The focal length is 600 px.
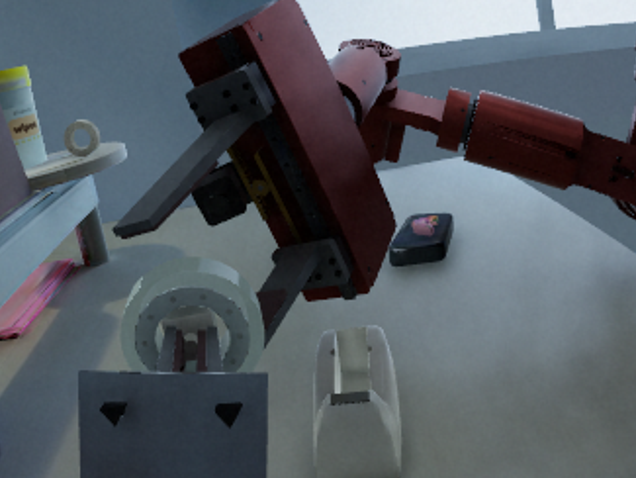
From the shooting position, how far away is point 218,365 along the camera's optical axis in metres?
0.17

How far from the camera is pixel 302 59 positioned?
317 millimetres

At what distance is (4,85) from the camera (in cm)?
59.7

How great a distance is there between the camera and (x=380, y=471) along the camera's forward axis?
1.031 feet

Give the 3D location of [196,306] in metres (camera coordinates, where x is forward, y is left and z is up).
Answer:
(0.200, 0.041, -0.023)

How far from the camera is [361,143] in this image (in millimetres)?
365

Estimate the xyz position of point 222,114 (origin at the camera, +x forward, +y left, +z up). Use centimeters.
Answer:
(28.6, 4.6, 6.1)

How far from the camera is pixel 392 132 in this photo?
0.50 m

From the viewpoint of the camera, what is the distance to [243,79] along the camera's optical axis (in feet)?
0.89

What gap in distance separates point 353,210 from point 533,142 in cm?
18.8

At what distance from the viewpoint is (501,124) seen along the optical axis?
0.44 metres

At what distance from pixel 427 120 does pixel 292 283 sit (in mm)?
233

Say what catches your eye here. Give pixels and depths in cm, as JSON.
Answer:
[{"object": "clear tape roll", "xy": [220, 288], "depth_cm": 19.5}, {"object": "white tape dispenser", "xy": [349, 381], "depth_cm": 40.2}, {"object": "round side shelf", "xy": [116, 153], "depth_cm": 63.9}, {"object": "black case", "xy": [417, 247], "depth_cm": 59.7}]

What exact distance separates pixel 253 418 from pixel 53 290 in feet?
2.19

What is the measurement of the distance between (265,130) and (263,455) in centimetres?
23.0
